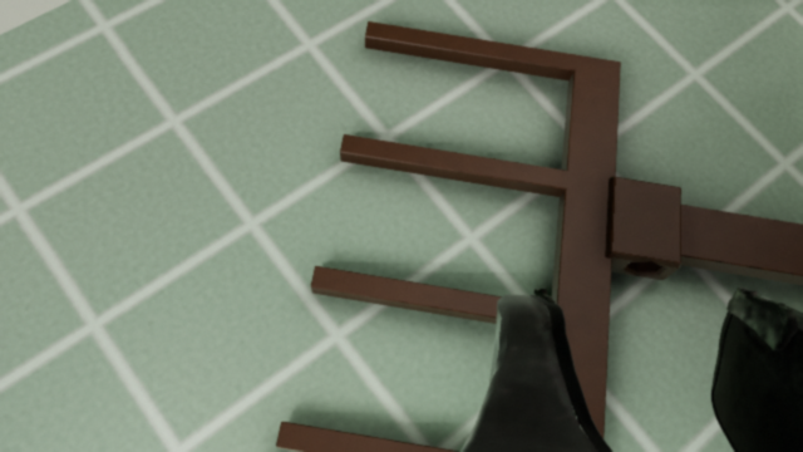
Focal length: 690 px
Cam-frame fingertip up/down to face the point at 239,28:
up
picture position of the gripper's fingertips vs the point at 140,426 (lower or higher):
higher
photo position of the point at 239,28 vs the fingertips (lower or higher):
higher
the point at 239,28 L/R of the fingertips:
left
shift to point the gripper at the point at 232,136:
left 87 millimetres, up 3 millimetres
